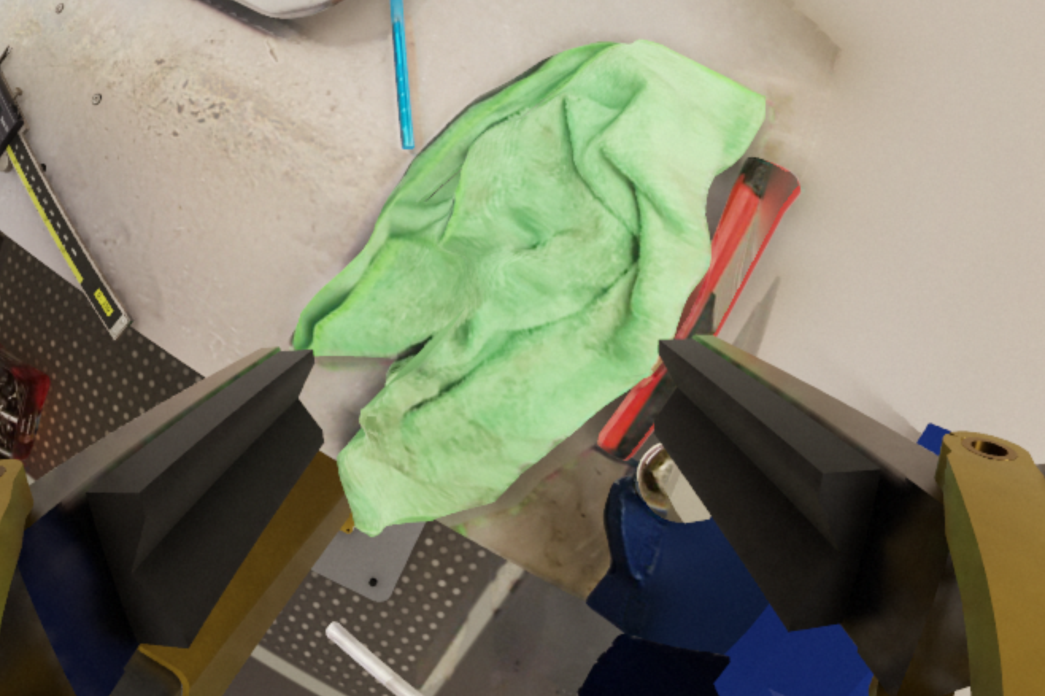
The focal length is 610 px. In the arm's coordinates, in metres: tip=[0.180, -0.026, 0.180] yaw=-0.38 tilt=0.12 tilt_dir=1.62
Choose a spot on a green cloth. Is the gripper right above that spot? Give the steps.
Green cloth: pixel (547, 212)
Where the gripper would land: (507, 333)
Offset right in the image: about 0.018 m
Offset up in the image: about 0.051 m
Image right, in the arm's axes = (cos(yaw), sin(yaw)) = (cos(-0.38), sin(-0.38)) = (0.929, -0.371)
Image up, in the arm's axes = (-sin(yaw), cos(yaw)) = (0.371, 0.929)
Move = offset right * image right + offset up * image up = 0.018 * (0.929, -0.371) + 0.051 * (0.371, 0.929) = (0.036, 0.041) m
New position = tip + move = (0.180, -0.026) + (0.036, 0.041) = (0.216, 0.015) m
Length of the move = sqrt(0.036^2 + 0.041^2) = 0.055 m
Lined up (within 0.02 m)? 0.055 >= 0.02, so no
